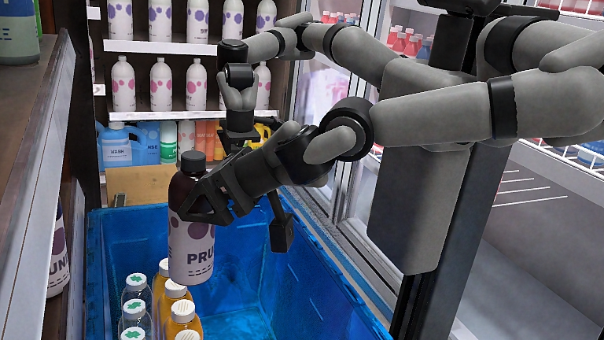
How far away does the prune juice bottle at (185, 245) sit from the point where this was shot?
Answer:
60.7 cm.
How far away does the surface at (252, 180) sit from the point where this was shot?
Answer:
54.8 cm.
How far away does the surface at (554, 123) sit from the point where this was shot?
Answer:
41.6 cm.
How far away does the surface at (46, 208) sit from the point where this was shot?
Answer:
32.6 cm.
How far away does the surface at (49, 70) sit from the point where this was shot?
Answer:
53.7 cm.
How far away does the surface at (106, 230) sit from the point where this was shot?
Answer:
90.6 cm.
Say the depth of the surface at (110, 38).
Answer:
204.2 cm.
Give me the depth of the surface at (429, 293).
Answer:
102.3 cm.
